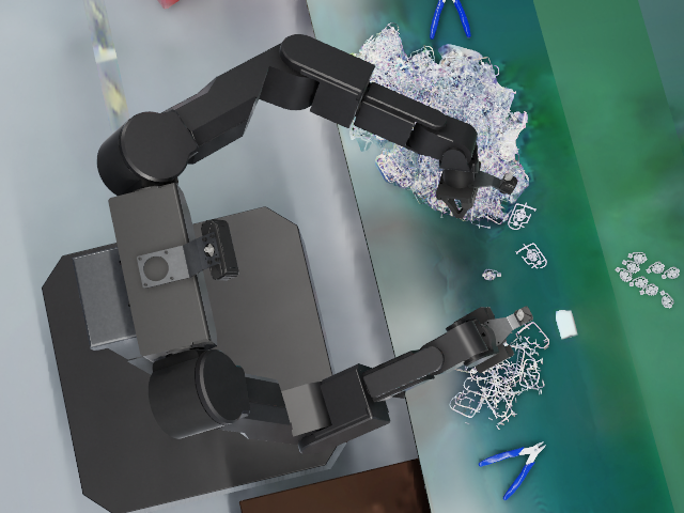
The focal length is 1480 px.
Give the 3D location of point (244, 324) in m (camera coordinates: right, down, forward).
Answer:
(-0.222, 0.154, 3.339)

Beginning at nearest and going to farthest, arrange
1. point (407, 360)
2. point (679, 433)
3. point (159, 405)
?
point (159, 405)
point (407, 360)
point (679, 433)

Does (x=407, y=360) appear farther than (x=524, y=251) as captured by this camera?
No

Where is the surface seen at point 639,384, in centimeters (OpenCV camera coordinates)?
(55.1, 23.6, 273.8)

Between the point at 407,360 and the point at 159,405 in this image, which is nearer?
the point at 159,405

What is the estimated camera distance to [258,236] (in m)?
3.374

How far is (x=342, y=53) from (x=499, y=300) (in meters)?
0.561

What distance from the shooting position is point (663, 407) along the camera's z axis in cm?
272.8

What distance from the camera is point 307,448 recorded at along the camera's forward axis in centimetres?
259.9

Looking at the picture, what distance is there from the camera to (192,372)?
2.271 meters

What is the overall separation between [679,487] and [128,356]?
1.030 meters

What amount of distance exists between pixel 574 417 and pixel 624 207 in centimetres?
40.9

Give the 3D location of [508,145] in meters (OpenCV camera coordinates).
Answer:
(0.318, -0.212, 2.827)

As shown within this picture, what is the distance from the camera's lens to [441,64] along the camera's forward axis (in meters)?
2.865

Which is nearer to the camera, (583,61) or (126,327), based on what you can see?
(126,327)

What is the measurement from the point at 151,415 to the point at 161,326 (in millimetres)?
1057

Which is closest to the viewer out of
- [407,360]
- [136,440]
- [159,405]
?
[159,405]

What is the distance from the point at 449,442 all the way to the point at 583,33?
0.833 m

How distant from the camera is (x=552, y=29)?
2.870m

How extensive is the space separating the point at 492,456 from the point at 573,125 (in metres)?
0.652

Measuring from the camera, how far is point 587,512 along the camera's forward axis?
8.858 ft

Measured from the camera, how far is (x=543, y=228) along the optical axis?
2.800 meters

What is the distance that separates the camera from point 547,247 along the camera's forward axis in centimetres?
279.3
